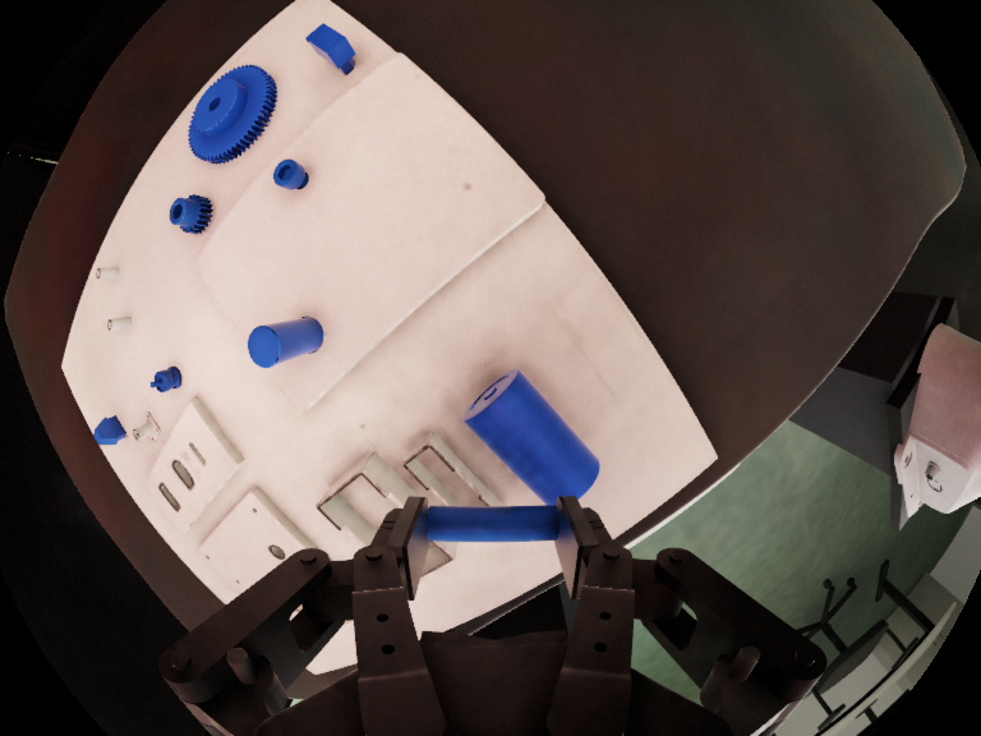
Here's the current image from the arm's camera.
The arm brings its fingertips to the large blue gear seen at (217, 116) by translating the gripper fourteen centimetres left, nineteen centimetres up and one centimetre forward.
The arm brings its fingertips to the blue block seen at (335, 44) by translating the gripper seven centimetres left, twenty-one centimetres up and one centimetre forward.
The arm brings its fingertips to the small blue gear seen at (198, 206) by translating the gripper sixteen centimetres left, fourteen centimetres up and three centimetres forward.
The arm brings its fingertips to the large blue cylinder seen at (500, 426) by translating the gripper zero centimetres right, four centimetres up and one centimetre forward.
